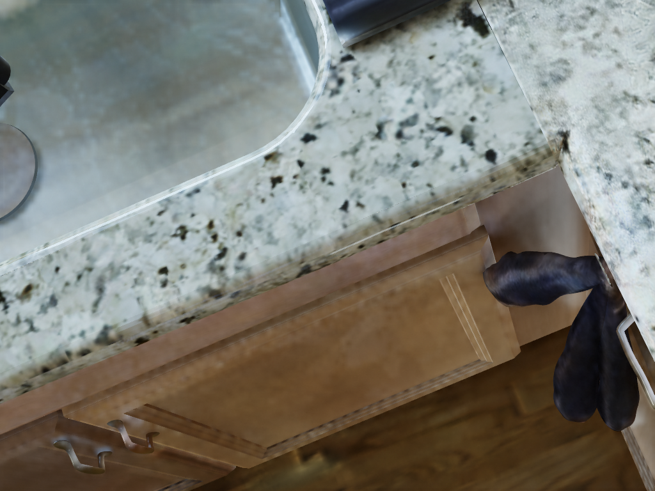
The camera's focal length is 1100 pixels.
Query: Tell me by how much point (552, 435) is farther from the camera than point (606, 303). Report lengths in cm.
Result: 71.6
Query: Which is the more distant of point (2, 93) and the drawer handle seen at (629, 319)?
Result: drawer handle seen at (629, 319)
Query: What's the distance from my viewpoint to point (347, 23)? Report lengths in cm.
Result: 81.1
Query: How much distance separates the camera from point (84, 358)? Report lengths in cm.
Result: 80.1
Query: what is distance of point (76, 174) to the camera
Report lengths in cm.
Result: 111.7
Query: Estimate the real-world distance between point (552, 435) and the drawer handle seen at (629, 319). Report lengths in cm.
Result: 79.3
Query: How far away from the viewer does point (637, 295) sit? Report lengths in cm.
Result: 72.6
